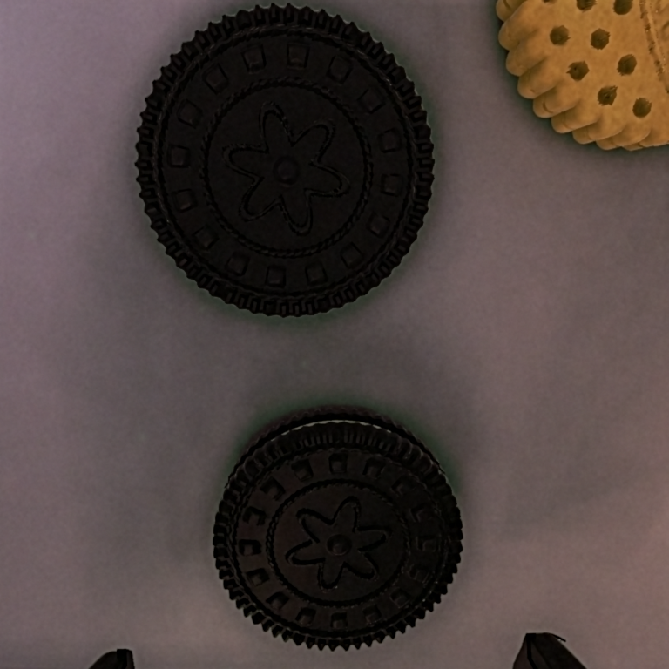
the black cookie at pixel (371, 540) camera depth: 9.7 centimetres
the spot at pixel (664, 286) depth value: 10.0 centimetres
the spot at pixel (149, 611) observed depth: 11.3 centimetres
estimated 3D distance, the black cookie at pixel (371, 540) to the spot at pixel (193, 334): 5.3 centimetres
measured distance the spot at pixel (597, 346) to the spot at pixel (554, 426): 1.9 centimetres
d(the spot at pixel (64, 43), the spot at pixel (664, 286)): 12.0 centimetres
